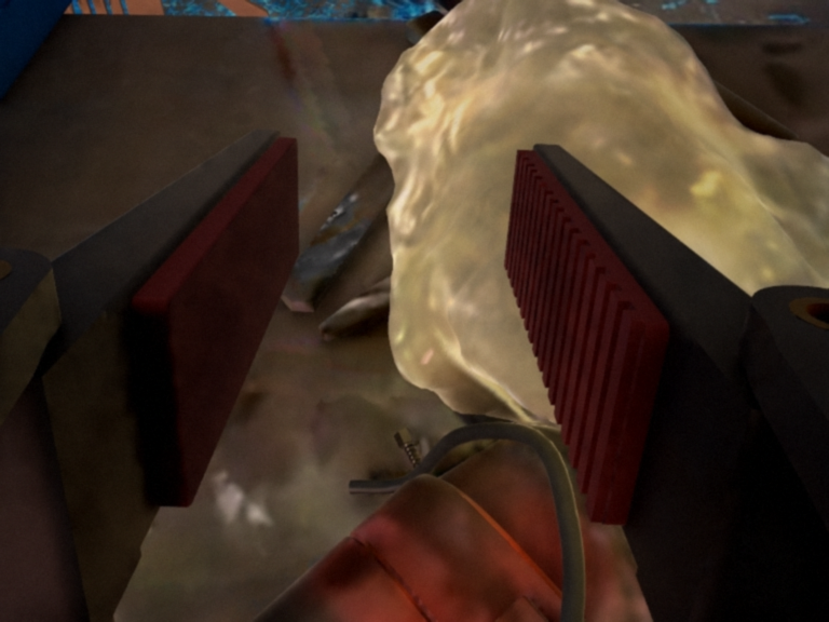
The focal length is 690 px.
[request] The short screw seen at (405, 440): how far in front of the fingers, along the direction the hand points?
[reply] Approximately 0.100 m.
[request] How far away does the small spanner seen at (363, 308) sit from the point where this was shot?
[reply] Depth: 0.297 m.
[request] For alignment with the spot at (498, 45), what lateral step should the arm take?
[reply] It's 0.032 m right.
[request] Which of the spot at (196, 162) or the spot at (785, 221) is nearest the gripper's fingertips?
[reply] The spot at (785, 221) is the closer one.
[request] The small spanner seen at (363, 308): does the gripper go up or down in its camera picture to point straight at it?
[reply] Go down to aim at the small spanner seen at (363, 308).
[request] What's the lateral misalignment of the small spanner seen at (363, 308) relative to the jaws?
[reply] It comes to 0.020 m left.
